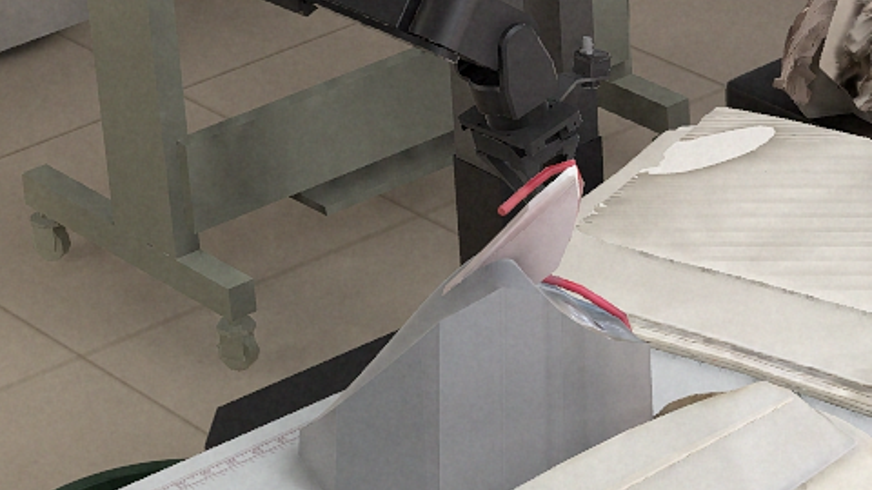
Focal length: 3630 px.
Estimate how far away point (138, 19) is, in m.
4.647
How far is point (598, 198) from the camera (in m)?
3.420
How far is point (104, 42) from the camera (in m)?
4.742
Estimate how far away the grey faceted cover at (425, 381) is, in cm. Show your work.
Real size ~ 28.3 cm
Opposite edges: (298, 446), (597, 294)
Size in the image = sqrt((597 - 298)**2 + (446 - 294)**2) = 335 px
Distance = focal length * real size / size in the image = 3630 * 28.3 / 335 = 306.7 cm
